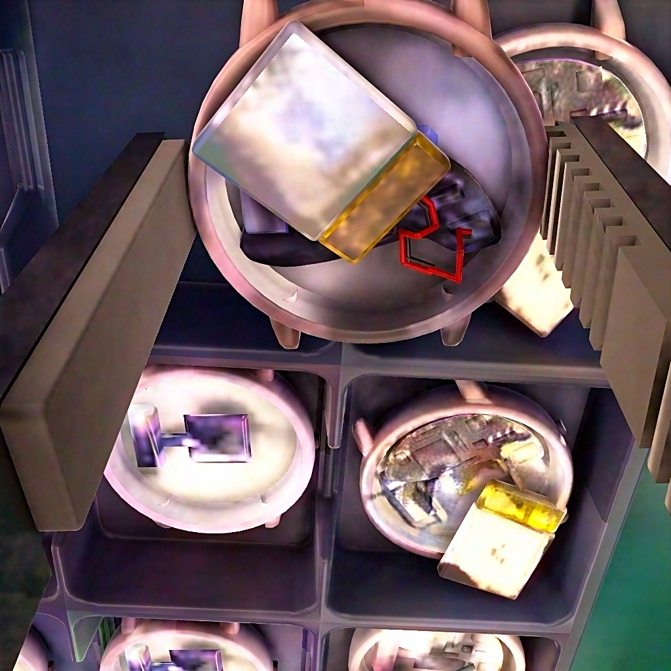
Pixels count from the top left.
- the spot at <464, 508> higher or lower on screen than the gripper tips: lower
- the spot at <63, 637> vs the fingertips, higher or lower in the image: lower
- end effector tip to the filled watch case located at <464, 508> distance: 10.2 cm
